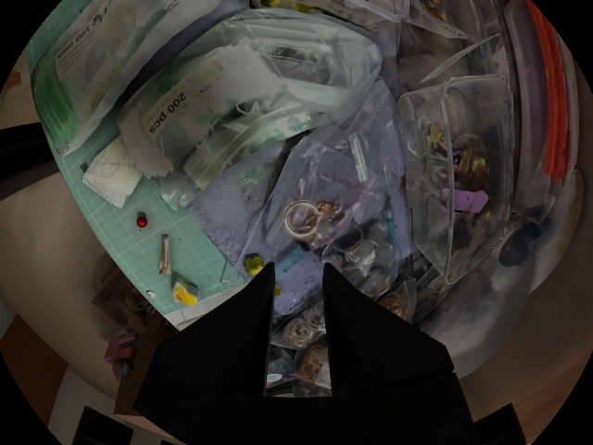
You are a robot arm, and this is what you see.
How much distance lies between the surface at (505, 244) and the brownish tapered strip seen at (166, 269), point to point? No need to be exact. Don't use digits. seventeen inches
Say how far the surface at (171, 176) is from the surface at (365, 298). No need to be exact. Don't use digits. six inches
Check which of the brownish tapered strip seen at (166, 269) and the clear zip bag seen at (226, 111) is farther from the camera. the brownish tapered strip
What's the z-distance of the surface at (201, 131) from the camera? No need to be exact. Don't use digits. five inches
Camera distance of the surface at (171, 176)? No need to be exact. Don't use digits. six inches
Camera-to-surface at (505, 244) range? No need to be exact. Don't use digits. eight inches
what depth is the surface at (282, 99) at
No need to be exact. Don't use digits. five inches
